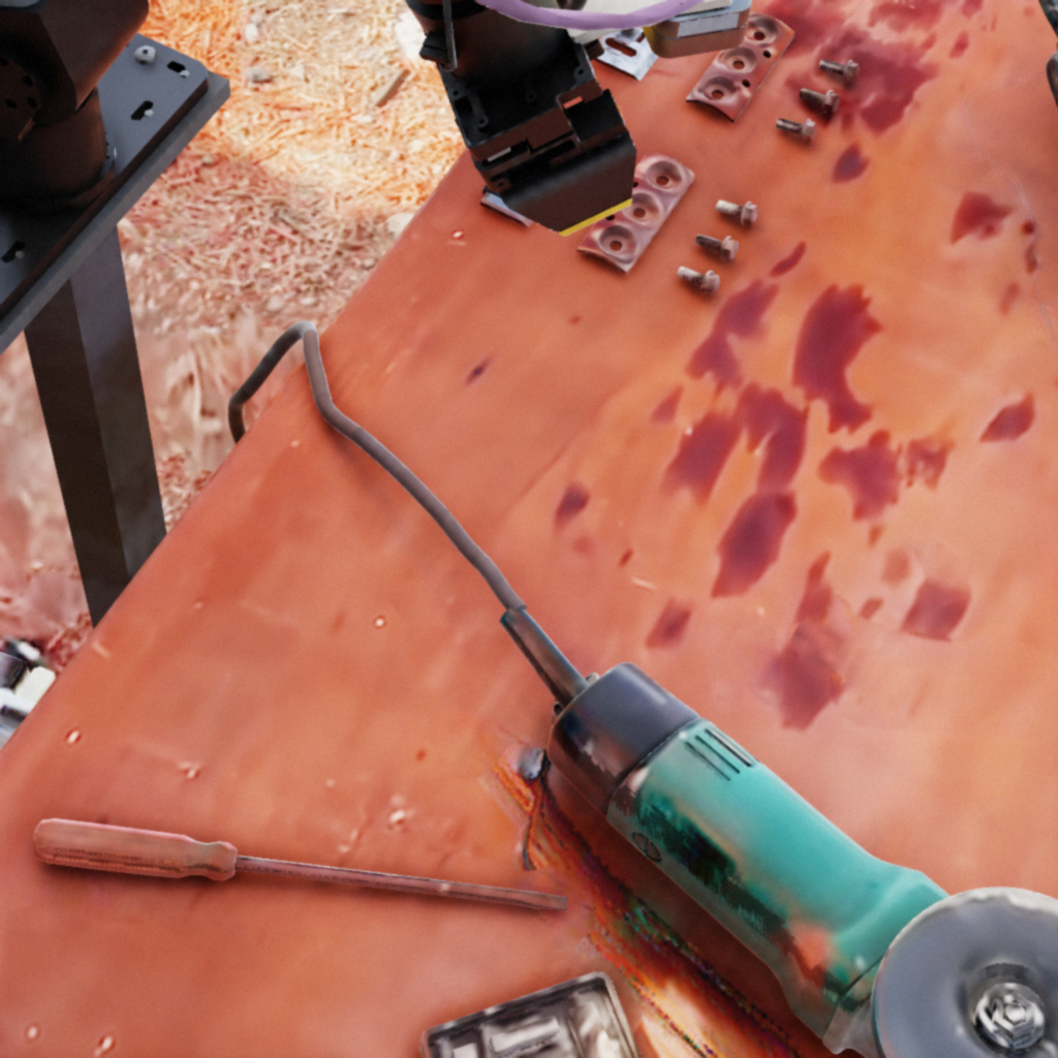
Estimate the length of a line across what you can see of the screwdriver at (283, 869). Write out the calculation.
Physical size ≈ 22.5 cm
Edges: (33, 838), (567, 905)
Apparent size = sqrt((567 - 33)^2 + (905 - 838)^2) = 538 px
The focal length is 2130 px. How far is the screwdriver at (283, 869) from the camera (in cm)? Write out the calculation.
Distance from the camera = focal length * physical size / apparent size = 2130 * 22.5 / 538 = 89.1 cm
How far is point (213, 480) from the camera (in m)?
1.006
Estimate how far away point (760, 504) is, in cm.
101.7
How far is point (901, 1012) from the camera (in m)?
0.795
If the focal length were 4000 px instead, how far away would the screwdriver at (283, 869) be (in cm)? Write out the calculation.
Distance from the camera = focal length * physical size / apparent size = 4000 * 22.5 / 538 = 167.3 cm
